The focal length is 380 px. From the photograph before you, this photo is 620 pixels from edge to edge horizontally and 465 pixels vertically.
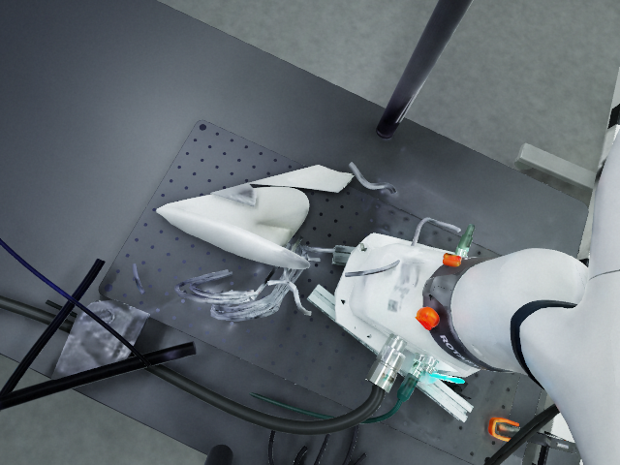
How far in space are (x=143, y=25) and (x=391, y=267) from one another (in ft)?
1.927

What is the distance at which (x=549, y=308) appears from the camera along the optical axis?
27.1cm

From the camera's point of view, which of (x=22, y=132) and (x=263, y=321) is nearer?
(x=263, y=321)

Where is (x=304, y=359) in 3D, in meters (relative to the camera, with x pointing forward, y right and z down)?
(0.544, -0.008, 0.180)

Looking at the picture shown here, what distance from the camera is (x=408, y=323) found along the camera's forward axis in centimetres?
43.8

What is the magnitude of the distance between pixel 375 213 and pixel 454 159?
18.2 cm

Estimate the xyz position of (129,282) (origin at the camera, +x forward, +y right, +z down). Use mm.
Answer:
(545, -256, 71)

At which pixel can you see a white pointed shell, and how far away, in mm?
(201, 217), 494 mm

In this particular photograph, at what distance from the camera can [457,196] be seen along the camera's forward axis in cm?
64.5

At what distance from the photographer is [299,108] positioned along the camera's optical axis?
2.144 feet

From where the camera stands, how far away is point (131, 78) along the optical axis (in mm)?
634

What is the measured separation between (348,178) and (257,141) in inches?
6.38

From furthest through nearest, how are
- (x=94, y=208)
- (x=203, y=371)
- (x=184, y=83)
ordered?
(x=184, y=83) > (x=94, y=208) > (x=203, y=371)

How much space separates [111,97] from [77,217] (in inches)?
8.05

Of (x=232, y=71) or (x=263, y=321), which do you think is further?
(x=232, y=71)

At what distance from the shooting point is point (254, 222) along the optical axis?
57.5 centimetres

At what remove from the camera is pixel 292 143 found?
636 mm

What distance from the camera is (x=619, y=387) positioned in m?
0.188
